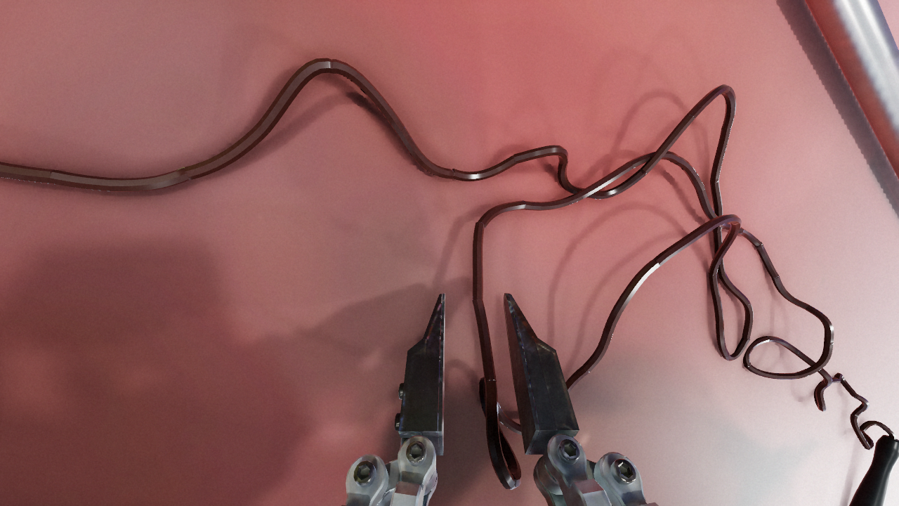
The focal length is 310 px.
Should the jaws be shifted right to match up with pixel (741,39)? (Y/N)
Y.
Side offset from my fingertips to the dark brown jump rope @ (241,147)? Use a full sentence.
Seen from the wrist camera, the dark brown jump rope is offset from the fingertips by 3.4 in to the left.
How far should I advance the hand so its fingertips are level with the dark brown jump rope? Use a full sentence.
Ignoring sideways offset, the dark brown jump rope is ahead of the fingertips along the tool axis by 0.6 in.
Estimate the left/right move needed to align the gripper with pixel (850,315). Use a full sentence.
In the left-right direction, pixel (850,315) is displaced from the claw by 14.7 in to the right.
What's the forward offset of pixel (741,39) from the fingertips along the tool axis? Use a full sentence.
Moving straight along its axis, the tool tip reaches the level of pixel (741,39) after 6.1 in.
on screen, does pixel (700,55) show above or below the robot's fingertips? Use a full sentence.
Pixel (700,55) appears above the robot's fingertips in the camera image.
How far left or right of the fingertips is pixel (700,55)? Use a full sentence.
Taken left-right from the claw, pixel (700,55) is located 5.8 in to the right.
